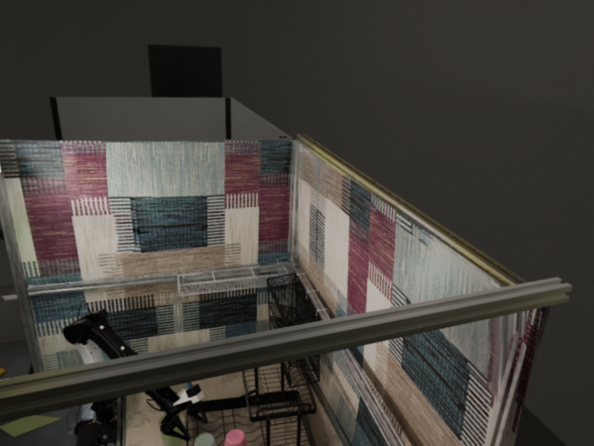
- Quick one: depth of the yellow-green flat strip near (34, 422)? Roughly is fine. Spell it out.
- One hundred sixty centimetres
- In this image, is the black wire tiered shelf near (303, 303) over 100 centimetres away from the camera?
- Yes
- Give the depth of the black dish rack near (267, 399) relative to the camera. Roughly is fine. Spell it out.
- One hundred sixty-eight centimetres
- Identify the one closer to the camera: the spot at (400, 212) or the spot at (122, 348).
- The spot at (400, 212)
- What's the camera's distance to the spot at (4, 189)? Roughly is fine. Spell it out.
- One hundred fifty centimetres
- Identify the one closer to the camera: the spot at (511, 274) or the spot at (309, 430).
- The spot at (511, 274)
- Give me the direct distance from the yellow-green flat strip near (34, 422) to the black wire tiered shelf near (303, 303). Roughly is fine. Spell it out.
- One hundred three centimetres
- What is the true 3D distance from the spot at (511, 274) to the black dish rack near (267, 399)? Roughly is fine. Spell it out.
- One hundred fifteen centimetres
